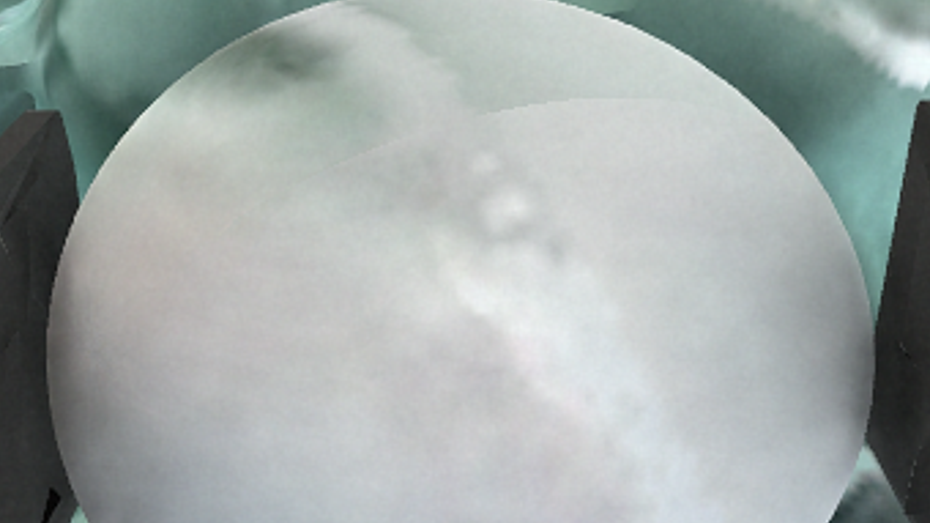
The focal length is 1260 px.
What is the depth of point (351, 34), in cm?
6.4
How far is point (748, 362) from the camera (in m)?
0.061
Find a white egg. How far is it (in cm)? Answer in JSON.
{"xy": [471, 321], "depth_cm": 5.5}
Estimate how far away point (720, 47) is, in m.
0.090
